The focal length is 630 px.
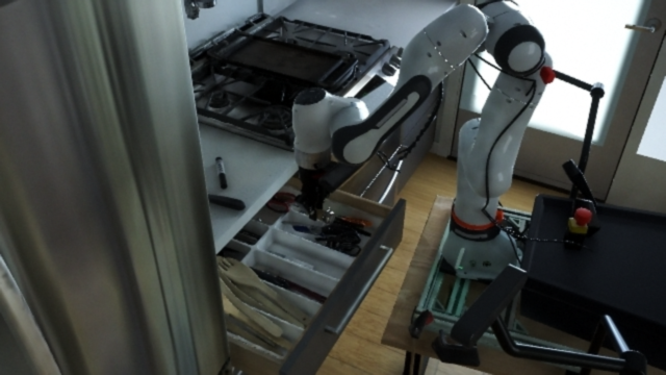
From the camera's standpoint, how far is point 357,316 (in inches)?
101.90

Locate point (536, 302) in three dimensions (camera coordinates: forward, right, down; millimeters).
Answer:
(1536, 495, 280)

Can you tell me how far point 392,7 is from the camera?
9.260ft

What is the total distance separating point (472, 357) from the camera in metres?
1.53

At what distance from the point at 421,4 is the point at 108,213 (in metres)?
2.31

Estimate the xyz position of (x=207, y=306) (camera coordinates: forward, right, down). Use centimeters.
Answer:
(119.4, -23.7, 22.5)

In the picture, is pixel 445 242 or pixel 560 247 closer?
pixel 560 247

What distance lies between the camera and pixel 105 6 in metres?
0.73

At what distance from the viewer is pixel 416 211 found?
310.3cm

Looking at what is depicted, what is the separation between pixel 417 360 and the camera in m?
2.05

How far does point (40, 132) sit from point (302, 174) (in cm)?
86.1

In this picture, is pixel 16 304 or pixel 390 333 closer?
pixel 16 304

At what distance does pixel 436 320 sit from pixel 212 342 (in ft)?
1.99

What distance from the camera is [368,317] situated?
2.58 m

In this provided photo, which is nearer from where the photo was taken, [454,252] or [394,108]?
[394,108]

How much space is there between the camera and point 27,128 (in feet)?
2.20

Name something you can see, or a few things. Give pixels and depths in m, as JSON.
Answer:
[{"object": "black griddle", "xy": [259, 51], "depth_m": 2.316}, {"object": "range grate", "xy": [202, 72], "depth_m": 2.242}, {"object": "wooden fork", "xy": [248, 276], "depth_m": 1.640}, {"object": "open drawer", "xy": [383, 245], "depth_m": 1.741}]

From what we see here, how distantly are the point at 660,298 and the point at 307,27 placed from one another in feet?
5.68
